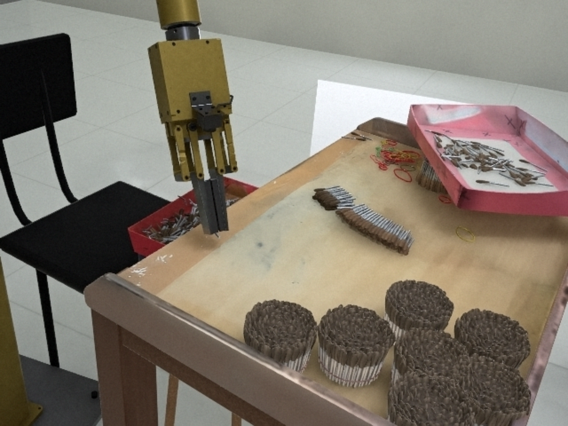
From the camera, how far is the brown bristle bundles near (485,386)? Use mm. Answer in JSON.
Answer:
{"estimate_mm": 519}
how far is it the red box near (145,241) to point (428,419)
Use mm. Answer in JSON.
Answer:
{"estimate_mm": 642}
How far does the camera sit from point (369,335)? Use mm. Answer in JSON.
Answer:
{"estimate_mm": 556}
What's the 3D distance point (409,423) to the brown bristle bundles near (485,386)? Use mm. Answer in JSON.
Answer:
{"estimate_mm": 95}
